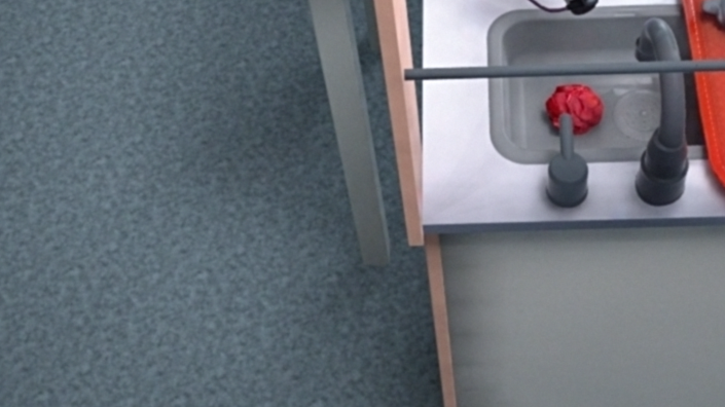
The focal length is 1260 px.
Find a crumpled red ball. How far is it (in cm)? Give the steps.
Position in the image: (572, 100)
Edge pixels: (546, 109), (603, 109)
Apparent size = 603 - 546 = 57 px
Physical size ≈ 5.7 cm
Distance = focal length · physical size / apparent size = 1260 · 5.7 / 57 = 126.0 cm
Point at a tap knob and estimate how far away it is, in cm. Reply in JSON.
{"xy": [563, 191], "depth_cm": 112.1}
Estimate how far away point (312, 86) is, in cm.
213.5
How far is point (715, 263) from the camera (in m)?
1.228
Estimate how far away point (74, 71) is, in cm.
216.7
